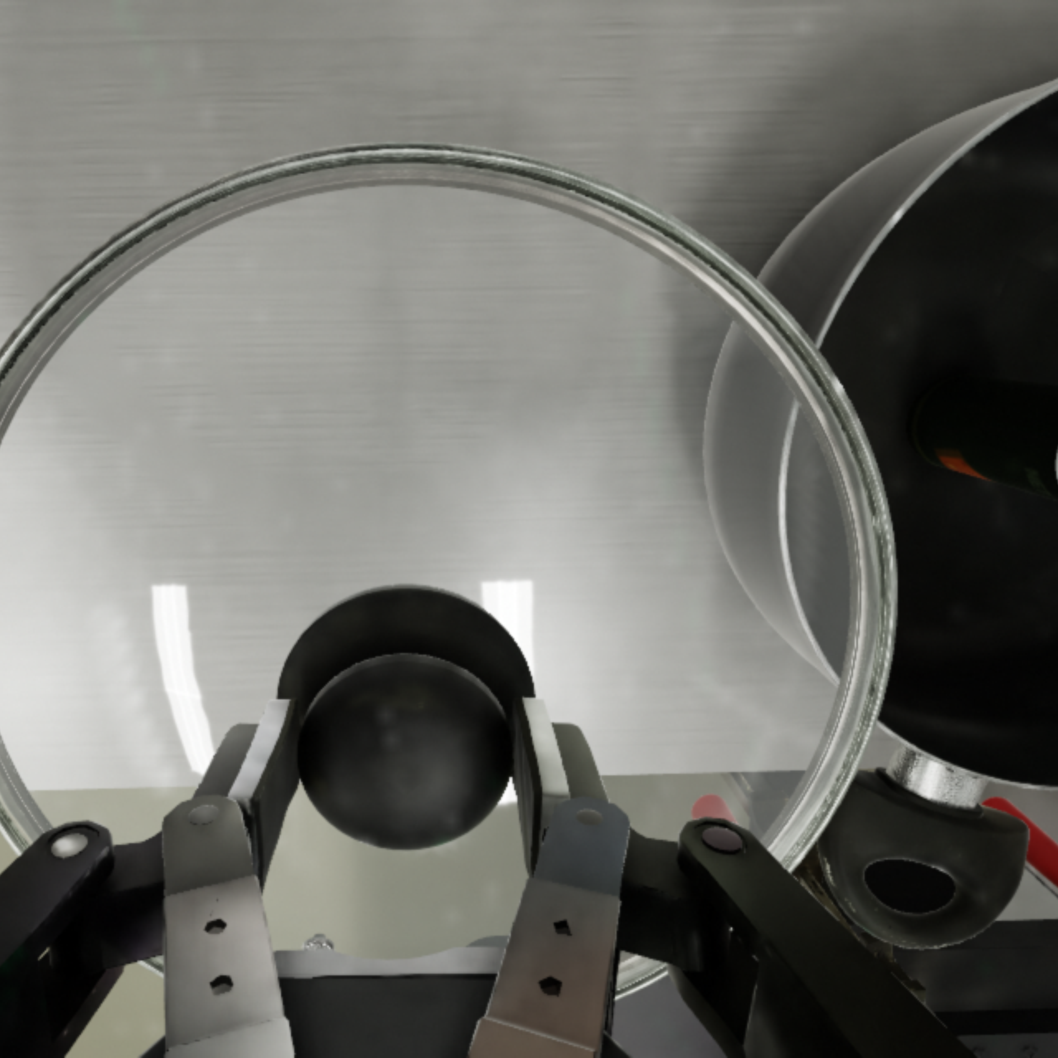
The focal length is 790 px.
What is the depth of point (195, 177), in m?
0.319
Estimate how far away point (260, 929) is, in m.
0.096
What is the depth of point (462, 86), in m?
0.311
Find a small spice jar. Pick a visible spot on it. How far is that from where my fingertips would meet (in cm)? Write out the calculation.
Where the fingertips would meet: pixel (406, 726), depth: about 17.2 cm
Small spice jar: pixel (981, 442), depth: about 29.8 cm
Ahead = object depth - fingertip depth = 29.8 - 17.2 = 12.6 cm
Right of the fingertips: about 21.4 cm
Down from the fingertips: about -7.6 cm
Distance = sqrt(ahead^2 + right^2 + down^2) = sqrt(12.6^2 + 21.4^2 + (-7.6)^2) = 26.0 cm
